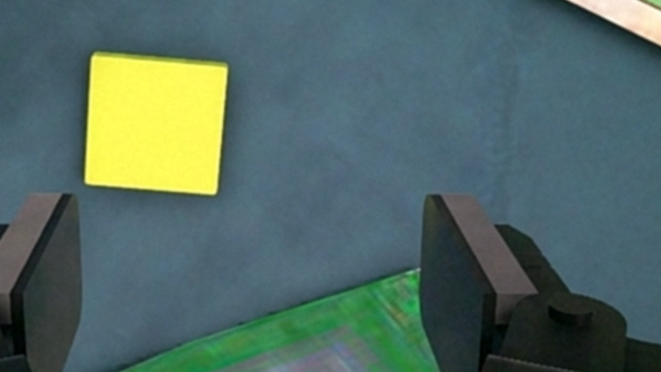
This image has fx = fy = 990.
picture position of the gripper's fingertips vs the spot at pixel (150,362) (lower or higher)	higher
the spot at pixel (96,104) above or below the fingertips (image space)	above
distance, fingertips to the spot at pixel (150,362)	14.1 centimeters
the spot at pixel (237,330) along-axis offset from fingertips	11.2 centimeters
